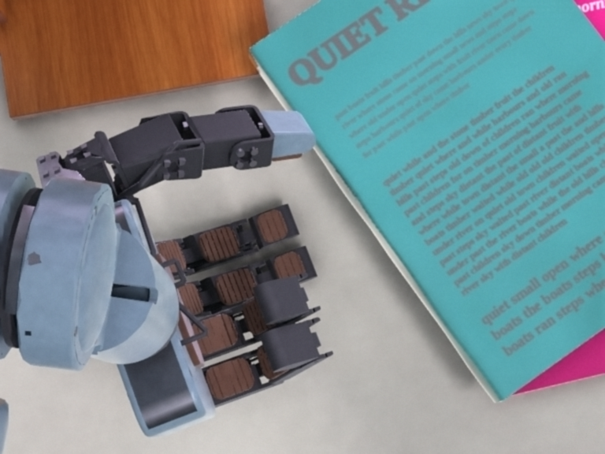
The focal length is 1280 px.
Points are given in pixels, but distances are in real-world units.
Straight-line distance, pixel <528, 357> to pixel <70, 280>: 14.6 in.
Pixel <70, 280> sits 15.4 in from the camera.
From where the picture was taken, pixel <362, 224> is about 30.4 in away.
